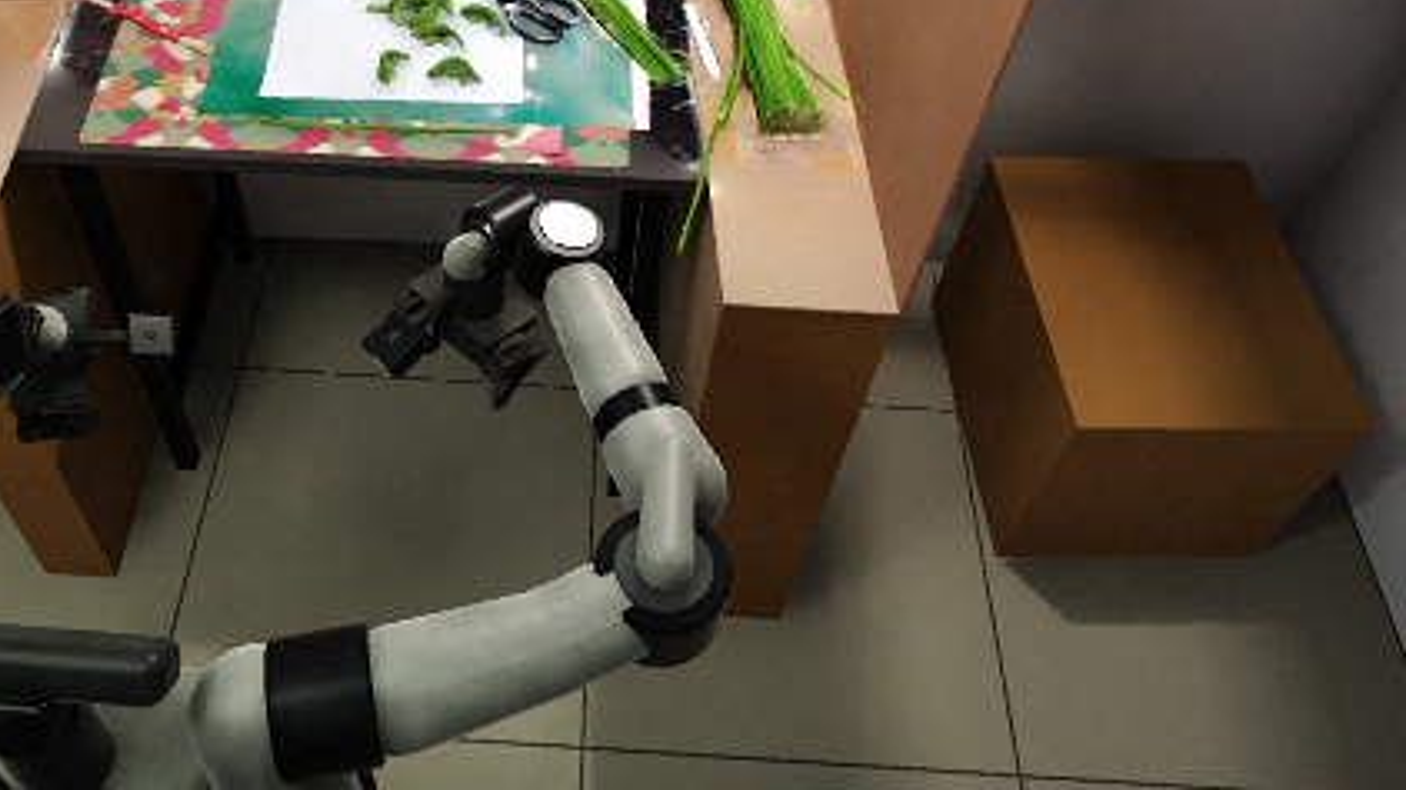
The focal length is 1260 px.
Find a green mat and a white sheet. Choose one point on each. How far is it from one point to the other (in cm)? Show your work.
Green mat: pixel (588, 61), depth: about 150.2 cm
White sheet: pixel (331, 41), depth: about 151.1 cm
Offset in the image plane: about 30.9 cm
Depth offset = 151.1 - 150.2 = 0.9 cm
Total distance = sqrt(offset in the image plane^2 + depth offset^2) = sqrt(30.9^2 + 0.9^2) = 30.9 cm
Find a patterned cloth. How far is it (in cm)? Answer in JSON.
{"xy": [141, 101], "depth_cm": 144.0}
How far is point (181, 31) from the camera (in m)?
1.517
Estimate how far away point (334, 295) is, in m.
2.218
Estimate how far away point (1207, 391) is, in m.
1.693
